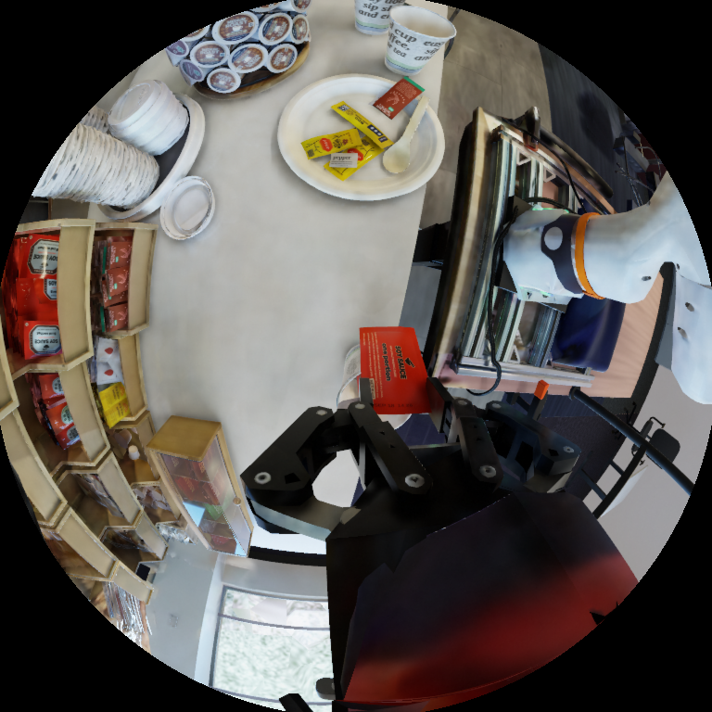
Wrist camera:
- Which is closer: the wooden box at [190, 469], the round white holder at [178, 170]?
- The round white holder.
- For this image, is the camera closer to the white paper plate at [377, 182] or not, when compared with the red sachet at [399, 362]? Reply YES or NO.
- NO.
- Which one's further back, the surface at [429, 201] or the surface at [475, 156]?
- The surface at [429, 201].
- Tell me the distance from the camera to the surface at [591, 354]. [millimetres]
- 443 millimeters.
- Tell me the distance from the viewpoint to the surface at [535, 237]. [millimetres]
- 270 millimeters.
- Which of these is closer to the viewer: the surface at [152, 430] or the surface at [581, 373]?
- The surface at [152, 430].
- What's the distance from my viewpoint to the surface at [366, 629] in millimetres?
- 23 millimeters.
